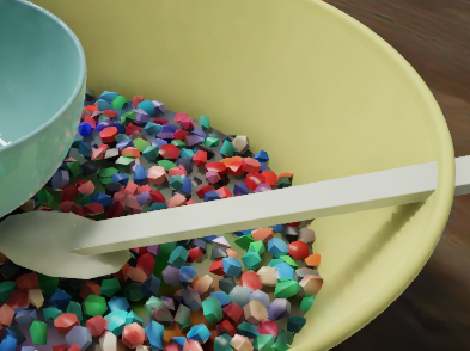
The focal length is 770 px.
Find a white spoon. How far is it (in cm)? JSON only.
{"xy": [53, 240], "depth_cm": 18.4}
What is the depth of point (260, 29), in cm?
23.5
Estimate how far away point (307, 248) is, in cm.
19.9
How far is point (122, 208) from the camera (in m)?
0.208
